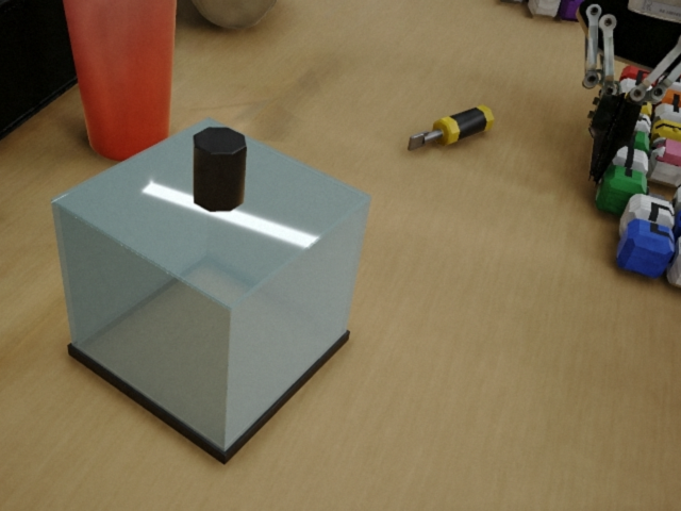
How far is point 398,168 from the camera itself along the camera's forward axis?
21.74 inches

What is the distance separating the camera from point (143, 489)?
32.4cm

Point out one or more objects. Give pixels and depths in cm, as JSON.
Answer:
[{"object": "translucent case", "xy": [225, 291], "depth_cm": 28.5}, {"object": "screwdriver", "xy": [457, 131], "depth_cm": 57.6}, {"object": "blue white blocks", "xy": [662, 234], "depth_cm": 47.5}, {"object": "pink block", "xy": [674, 152], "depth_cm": 56.3}]

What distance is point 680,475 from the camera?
36.9 centimetres

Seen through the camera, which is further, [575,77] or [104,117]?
[575,77]

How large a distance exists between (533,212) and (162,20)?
0.923 ft

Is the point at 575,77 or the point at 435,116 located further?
the point at 575,77

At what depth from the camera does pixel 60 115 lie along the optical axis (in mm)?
550

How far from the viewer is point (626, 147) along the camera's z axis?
1.834 feet

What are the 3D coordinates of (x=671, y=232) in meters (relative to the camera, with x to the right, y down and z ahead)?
(0.213, -0.015, 0.484)

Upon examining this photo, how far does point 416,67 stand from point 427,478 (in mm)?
442

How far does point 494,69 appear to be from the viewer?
70.8 cm

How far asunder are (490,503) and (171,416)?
0.152m

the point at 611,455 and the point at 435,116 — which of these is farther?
the point at 435,116

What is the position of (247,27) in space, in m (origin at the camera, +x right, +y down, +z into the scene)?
(-0.088, -0.217, 0.706)

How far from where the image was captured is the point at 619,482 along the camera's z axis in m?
0.360

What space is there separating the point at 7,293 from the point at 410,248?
0.240 metres

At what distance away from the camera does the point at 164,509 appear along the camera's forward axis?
318 millimetres
